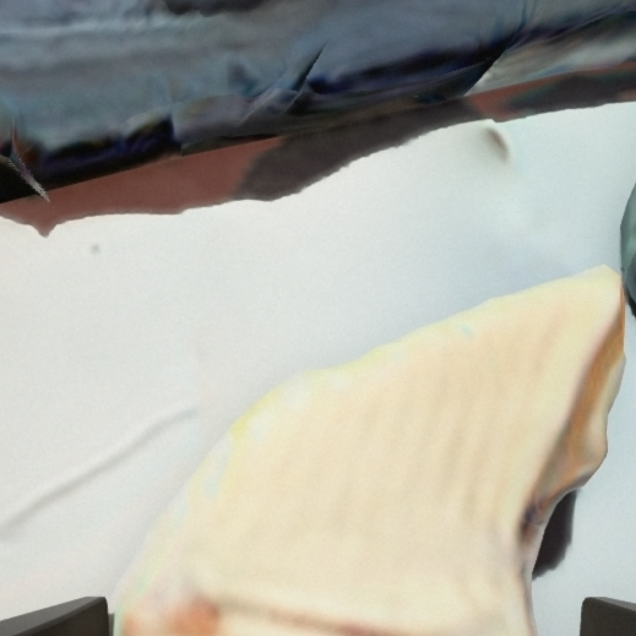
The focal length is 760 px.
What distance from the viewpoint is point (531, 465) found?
0.11 m

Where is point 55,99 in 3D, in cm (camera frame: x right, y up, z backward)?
(-5.3, 4.4, -15.3)

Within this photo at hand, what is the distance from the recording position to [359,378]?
0.367ft

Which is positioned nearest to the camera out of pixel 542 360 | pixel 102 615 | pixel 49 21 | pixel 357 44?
pixel 102 615

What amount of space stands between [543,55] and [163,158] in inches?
3.99

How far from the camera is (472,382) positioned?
0.361ft

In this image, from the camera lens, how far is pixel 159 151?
0.19 m

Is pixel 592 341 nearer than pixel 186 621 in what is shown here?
No

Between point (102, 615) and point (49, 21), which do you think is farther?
point (49, 21)

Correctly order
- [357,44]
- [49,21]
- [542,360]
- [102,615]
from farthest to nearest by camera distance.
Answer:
1. [357,44]
2. [49,21]
3. [542,360]
4. [102,615]

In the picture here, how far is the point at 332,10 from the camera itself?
0.16m

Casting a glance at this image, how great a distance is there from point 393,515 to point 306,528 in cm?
1.2

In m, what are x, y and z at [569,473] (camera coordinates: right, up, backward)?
(0.036, -0.022, -0.109)

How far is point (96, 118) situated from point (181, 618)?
4.27 inches

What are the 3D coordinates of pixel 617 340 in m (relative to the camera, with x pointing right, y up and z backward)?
(0.045, -0.003, -0.114)

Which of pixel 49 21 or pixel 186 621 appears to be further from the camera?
pixel 49 21

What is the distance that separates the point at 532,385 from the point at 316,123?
0.388 ft

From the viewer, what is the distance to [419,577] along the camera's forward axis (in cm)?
9.8

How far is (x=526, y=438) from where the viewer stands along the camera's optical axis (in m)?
0.11

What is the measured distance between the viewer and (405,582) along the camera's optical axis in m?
0.10

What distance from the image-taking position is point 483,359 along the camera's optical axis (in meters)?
0.11

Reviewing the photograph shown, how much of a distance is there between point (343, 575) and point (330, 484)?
0.01 metres
